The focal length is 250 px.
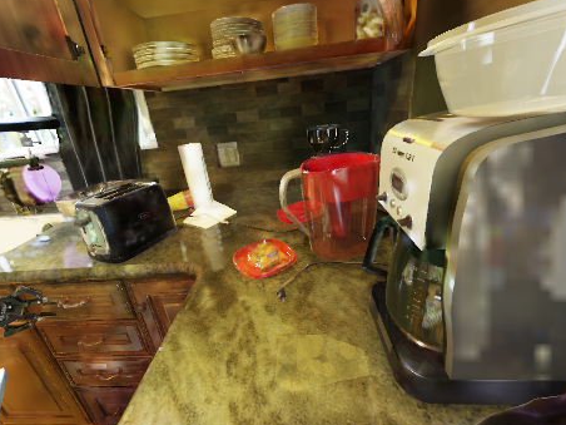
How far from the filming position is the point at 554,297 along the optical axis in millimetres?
275

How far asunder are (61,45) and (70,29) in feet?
0.210

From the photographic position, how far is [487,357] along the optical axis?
315mm

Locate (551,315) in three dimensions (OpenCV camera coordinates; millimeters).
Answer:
(288, 107, 284)

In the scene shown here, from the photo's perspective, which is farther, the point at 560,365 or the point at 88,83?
the point at 88,83

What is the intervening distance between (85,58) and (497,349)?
1.104 metres

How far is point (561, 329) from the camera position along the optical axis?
0.292m

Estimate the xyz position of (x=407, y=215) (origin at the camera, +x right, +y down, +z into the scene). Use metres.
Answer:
(0.146, -0.001, 0.302)

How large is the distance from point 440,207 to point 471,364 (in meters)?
0.212

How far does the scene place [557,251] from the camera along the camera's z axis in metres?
0.252

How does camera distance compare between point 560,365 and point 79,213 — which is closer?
point 560,365

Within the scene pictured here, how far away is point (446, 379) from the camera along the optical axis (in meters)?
0.334

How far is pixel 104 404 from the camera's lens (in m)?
1.010

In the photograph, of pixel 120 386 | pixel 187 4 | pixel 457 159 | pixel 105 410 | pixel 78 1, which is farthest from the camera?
pixel 105 410

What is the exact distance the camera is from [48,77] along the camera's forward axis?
572 mm

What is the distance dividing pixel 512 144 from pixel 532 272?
0.463 feet

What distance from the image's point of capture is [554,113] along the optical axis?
21.8 centimetres
